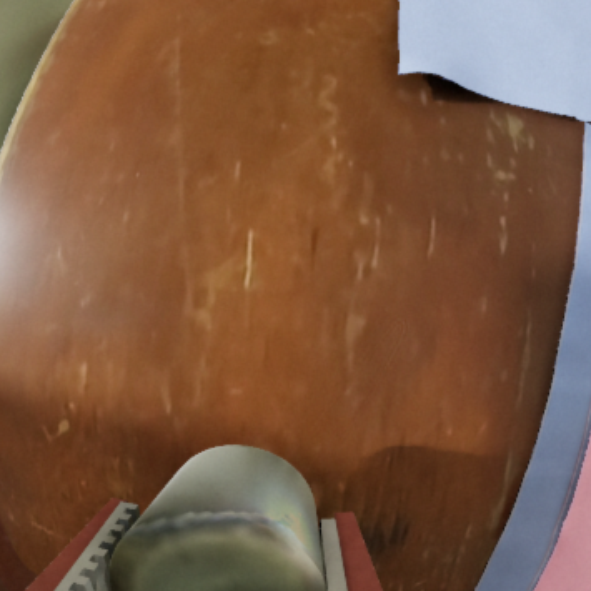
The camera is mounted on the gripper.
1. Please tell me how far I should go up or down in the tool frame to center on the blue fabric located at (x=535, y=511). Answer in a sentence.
For the arm to point straight at the blue fabric located at (x=535, y=511), its up/down shift in the tool frame is 1.5 in down.
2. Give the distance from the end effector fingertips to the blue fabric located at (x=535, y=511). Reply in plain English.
Straight-line range from the fingertips to the blue fabric located at (x=535, y=511): 4.9 in.
